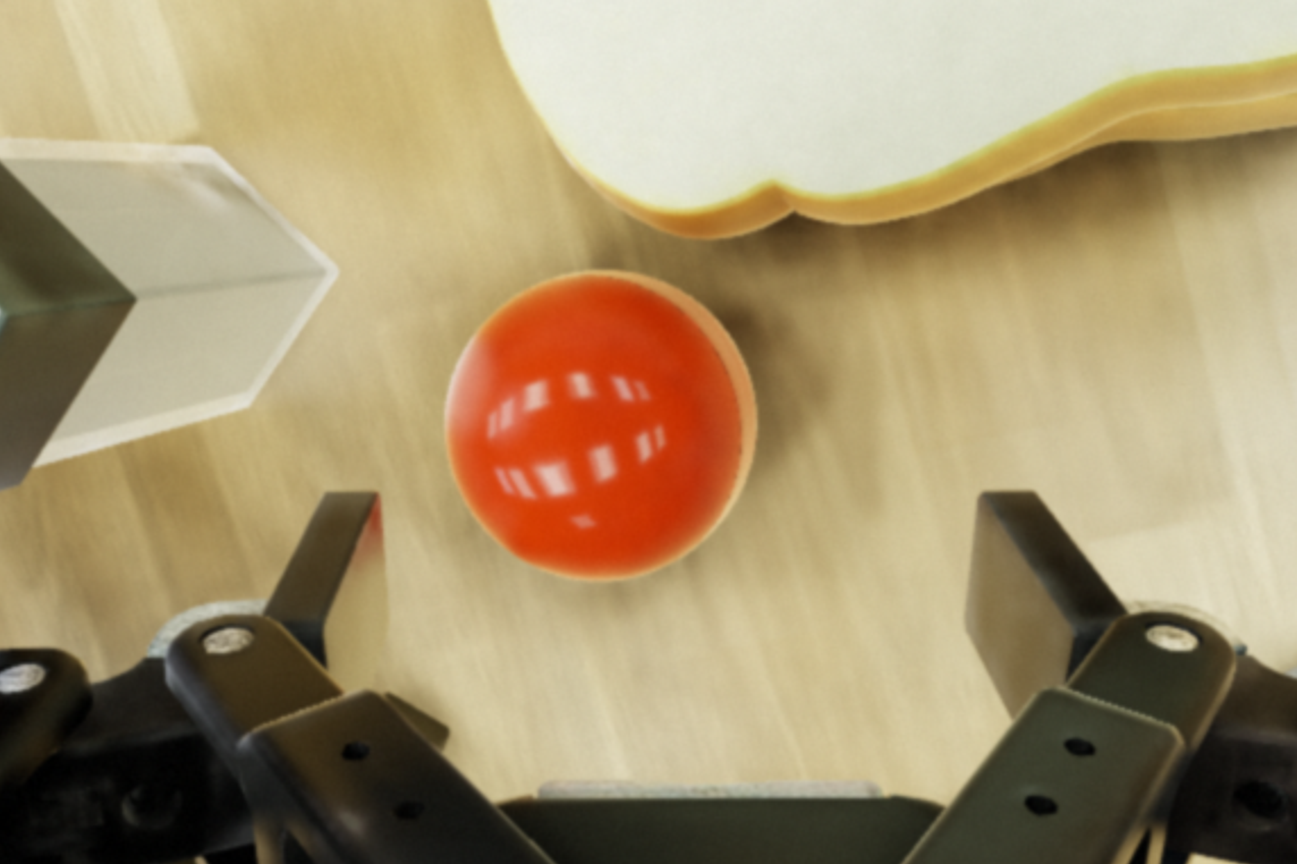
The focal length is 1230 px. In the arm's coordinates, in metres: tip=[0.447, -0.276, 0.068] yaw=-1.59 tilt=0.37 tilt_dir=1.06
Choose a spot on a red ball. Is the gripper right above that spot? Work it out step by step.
Red ball: pixel (749, 429)
Spot straight below the gripper: (781, 424)
Offset right in the picture ~ -0.001 m
Offset up in the picture ~ 0.004 m
Picture right, in the arm's axes = (cos(yaw), sin(yaw)) = (cos(-1.59), sin(-1.59)) = (-0.019, -1.000)
Picture up, in the arm's axes = (-sin(yaw), cos(yaw)) = (1.000, -0.019)
Move = offset right * picture right + offset up * picture up = -0.001 * (-0.019, -1.000) + 0.004 * (1.000, -0.019) = (0.004, 0.001) m
Goal = tip + move = (0.447, -0.276) + (0.004, 0.001) = (0.451, -0.275) m
Length of the move = sqrt(0.004**2 + 0.001**2) = 0.004 m
Lined up (within 0.02 m)? 0.004 < 0.02, so yes
